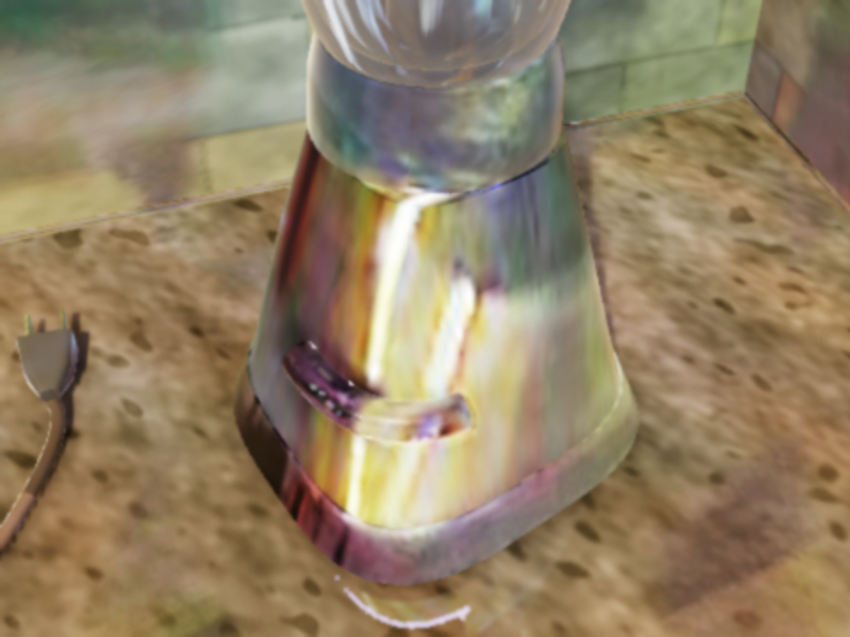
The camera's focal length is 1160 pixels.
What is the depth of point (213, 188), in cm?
52.0
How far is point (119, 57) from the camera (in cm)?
46.1
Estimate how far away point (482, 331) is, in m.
0.356
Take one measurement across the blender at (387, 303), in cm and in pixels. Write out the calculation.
Physical size: about 11.9 cm
Opposite edges: (255, 331), (593, 261)
Size in the image = sqrt((593 - 255)^2 + (331 - 261)^2) = 345 px
